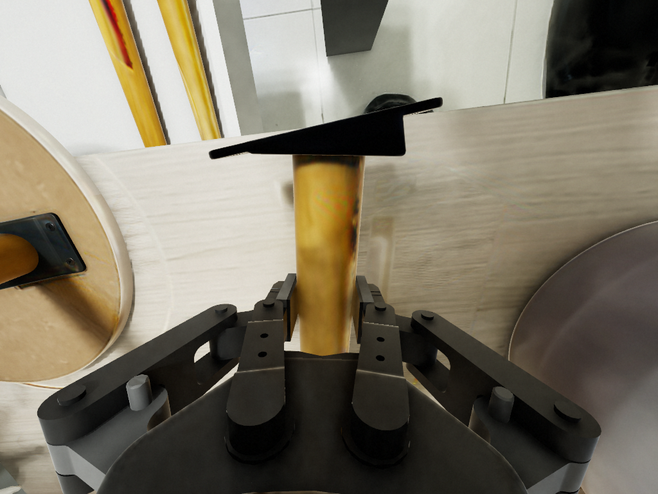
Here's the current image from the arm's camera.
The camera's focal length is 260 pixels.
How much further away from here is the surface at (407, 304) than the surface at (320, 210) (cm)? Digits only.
12.3
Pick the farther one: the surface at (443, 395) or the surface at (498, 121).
surface at (498, 121)
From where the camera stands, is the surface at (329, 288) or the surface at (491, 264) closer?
surface at (329, 288)
